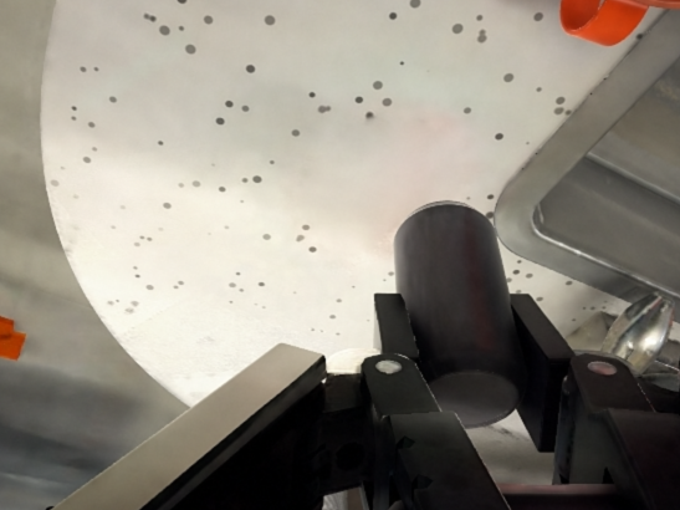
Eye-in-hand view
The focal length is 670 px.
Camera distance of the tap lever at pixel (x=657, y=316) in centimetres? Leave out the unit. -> 26.2
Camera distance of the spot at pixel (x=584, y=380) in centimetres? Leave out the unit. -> 12.0
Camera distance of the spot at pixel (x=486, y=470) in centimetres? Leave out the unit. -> 8.8
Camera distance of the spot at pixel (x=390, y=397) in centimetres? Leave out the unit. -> 11.3
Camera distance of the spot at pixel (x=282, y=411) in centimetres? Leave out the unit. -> 10.7
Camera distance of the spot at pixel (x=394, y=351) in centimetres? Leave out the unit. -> 13.6
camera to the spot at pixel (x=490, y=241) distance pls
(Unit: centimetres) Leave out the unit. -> 16.9
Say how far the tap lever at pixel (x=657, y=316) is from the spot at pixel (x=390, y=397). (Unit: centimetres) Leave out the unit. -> 18.7
